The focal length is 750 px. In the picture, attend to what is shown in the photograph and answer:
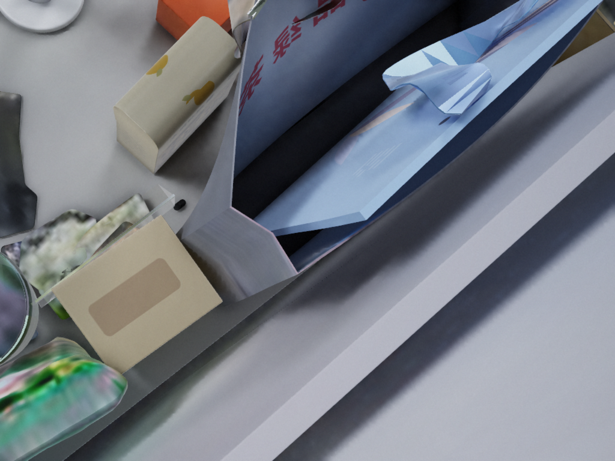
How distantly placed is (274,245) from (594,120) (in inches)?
7.04

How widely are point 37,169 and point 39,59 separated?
0.094 m

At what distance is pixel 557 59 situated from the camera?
1.481 ft

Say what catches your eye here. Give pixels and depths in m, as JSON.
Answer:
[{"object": "small box", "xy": [134, 301], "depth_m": 0.531}, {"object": "cream box", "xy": [148, 127], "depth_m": 0.534}]

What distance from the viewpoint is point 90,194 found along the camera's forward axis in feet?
2.060

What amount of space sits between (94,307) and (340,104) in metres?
0.289

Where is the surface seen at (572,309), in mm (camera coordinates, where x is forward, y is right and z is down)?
(342, 120, 36)

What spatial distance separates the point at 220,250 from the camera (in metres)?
0.513

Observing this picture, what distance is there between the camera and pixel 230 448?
0.343m

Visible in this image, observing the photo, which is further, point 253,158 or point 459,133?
point 253,158

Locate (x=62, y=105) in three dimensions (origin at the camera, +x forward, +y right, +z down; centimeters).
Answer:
(63.1, -20.6, -10.5)

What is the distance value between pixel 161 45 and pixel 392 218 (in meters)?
0.252

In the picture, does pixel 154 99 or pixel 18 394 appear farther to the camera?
pixel 154 99

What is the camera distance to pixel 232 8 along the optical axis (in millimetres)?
462

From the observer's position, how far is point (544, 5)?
48.5 centimetres

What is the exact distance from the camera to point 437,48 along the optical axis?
0.508m

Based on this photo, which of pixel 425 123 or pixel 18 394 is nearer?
pixel 425 123

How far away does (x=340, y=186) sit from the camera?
44.9 centimetres
